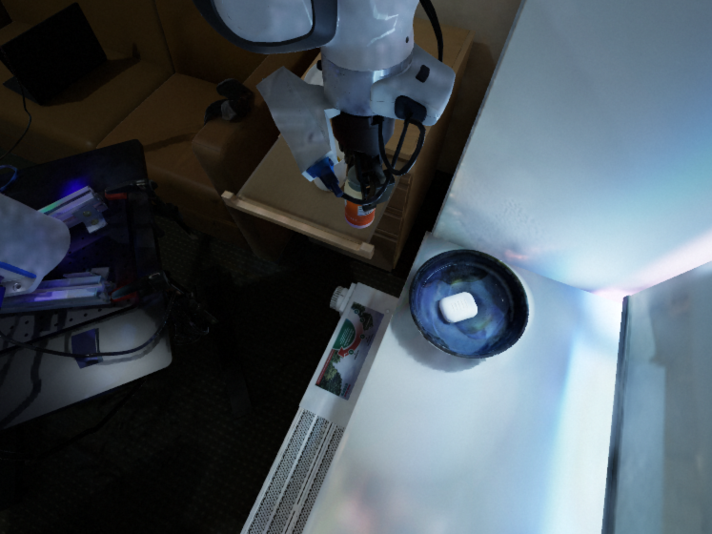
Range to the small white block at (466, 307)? ~552 millimeters
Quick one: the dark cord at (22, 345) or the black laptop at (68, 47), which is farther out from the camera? The black laptop
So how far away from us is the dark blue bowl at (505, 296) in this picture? ~561 millimeters
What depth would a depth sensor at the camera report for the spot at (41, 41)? ~1153 millimeters
